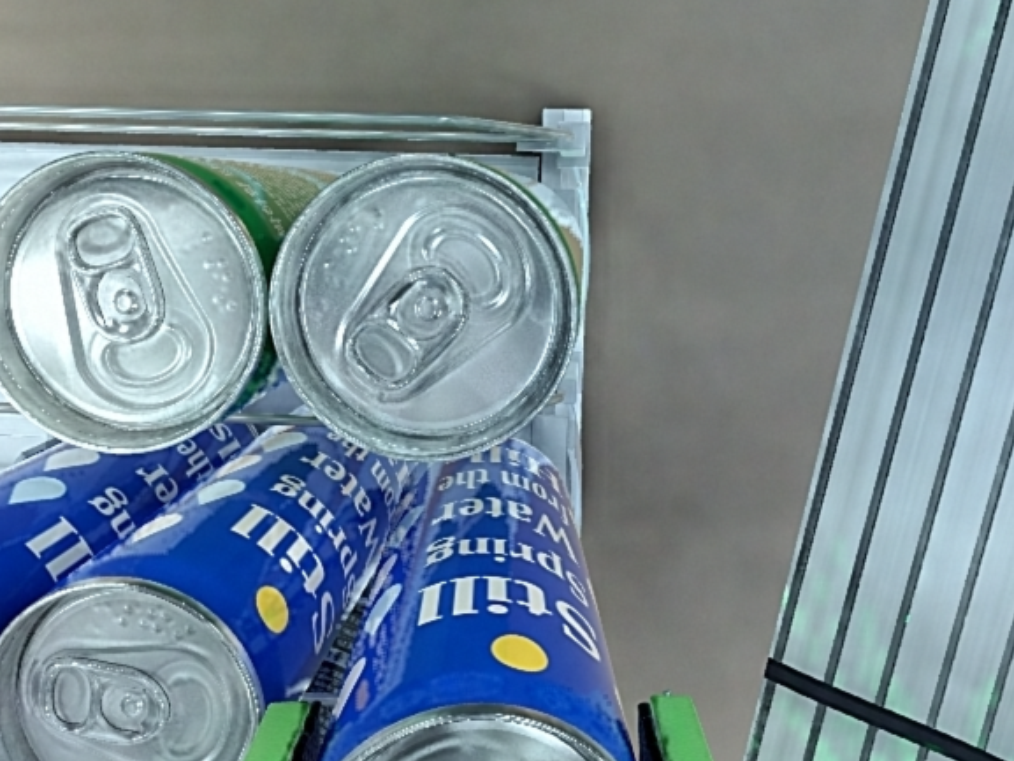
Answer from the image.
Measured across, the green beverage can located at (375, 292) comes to 2.1 inches.
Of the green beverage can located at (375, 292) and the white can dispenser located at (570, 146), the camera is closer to the green beverage can.
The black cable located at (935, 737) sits 14.7 inches from the camera.
